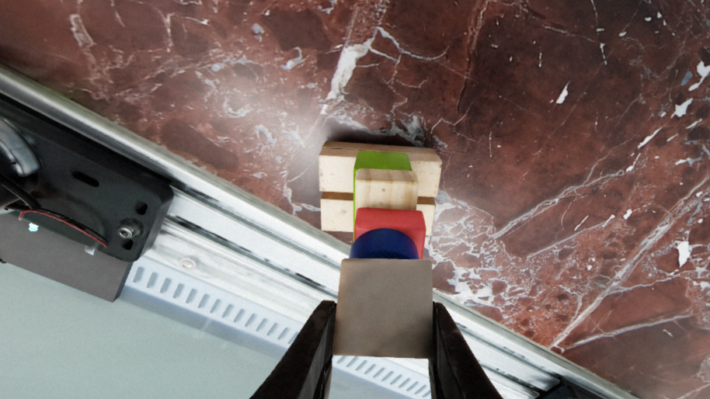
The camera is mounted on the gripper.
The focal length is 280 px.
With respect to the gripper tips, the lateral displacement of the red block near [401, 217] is 0.7cm right.
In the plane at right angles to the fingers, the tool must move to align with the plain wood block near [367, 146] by 1.3cm left and 1.9cm up.
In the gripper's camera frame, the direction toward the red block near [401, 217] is up.
